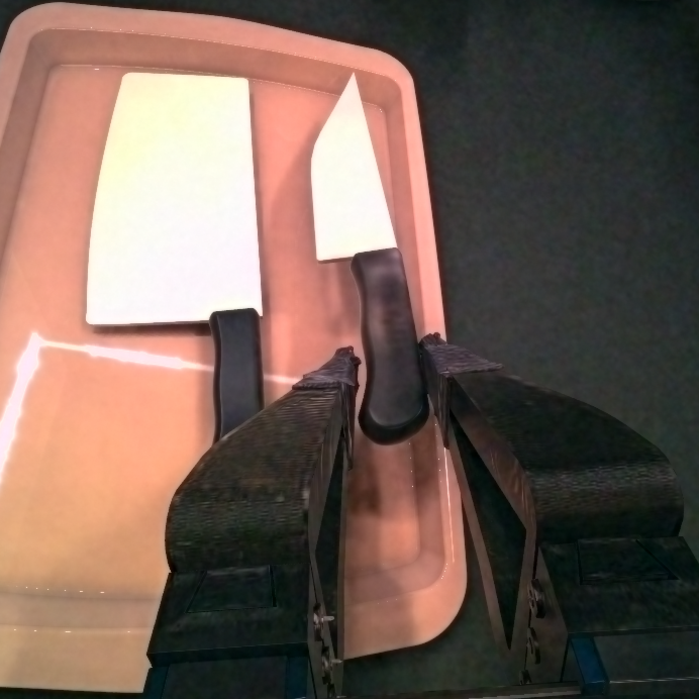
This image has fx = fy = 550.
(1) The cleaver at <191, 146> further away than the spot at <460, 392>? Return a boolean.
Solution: true
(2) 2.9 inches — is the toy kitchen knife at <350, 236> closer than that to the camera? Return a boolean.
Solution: false
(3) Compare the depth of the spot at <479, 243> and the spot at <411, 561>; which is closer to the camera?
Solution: the spot at <411, 561>
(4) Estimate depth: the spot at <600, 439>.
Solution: 3.2 inches
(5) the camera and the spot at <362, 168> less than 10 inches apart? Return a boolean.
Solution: true
